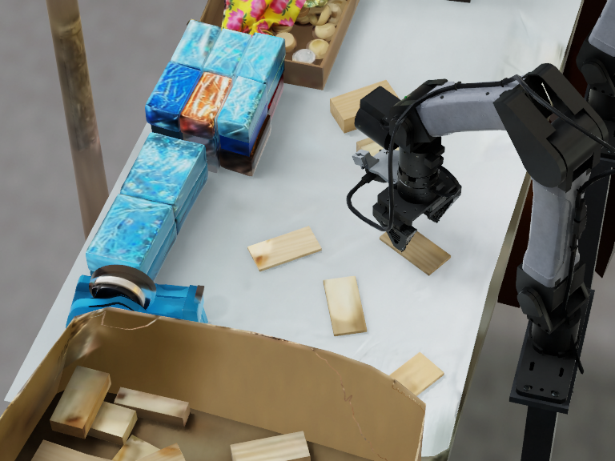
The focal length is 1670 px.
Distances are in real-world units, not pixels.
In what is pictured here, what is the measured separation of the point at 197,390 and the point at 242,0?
75.7 cm

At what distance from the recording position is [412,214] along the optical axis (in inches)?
90.44

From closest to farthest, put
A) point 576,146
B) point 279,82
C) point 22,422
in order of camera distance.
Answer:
point 576,146
point 22,422
point 279,82

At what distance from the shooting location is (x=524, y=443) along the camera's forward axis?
2.463 metres

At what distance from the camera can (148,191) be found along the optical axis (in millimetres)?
2403

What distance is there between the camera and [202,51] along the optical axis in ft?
8.359

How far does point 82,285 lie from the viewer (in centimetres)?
231.0

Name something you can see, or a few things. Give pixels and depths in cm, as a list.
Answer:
- blue wrapped block [175, 92]: 249.2 cm
- turquoise wrapped block [170, 157]: 244.6 cm
- thin wooden board [352, 314]: 234.2 cm
- orange wrapped block [199, 116]: 245.9 cm

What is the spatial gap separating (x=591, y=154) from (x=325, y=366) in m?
0.431

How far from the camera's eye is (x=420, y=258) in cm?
240.5

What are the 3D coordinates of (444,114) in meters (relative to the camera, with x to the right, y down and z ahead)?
(0.174, -0.148, 2.128)

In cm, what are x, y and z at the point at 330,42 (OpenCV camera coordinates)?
(3.6, -29.9, 263.8)

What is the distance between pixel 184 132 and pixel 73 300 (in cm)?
33.0

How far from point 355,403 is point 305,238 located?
1.229ft

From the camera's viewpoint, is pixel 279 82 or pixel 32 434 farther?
pixel 279 82

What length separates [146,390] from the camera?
2225 mm

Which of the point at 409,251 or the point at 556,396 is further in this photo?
the point at 409,251

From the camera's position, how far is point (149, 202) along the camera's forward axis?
7.844 ft
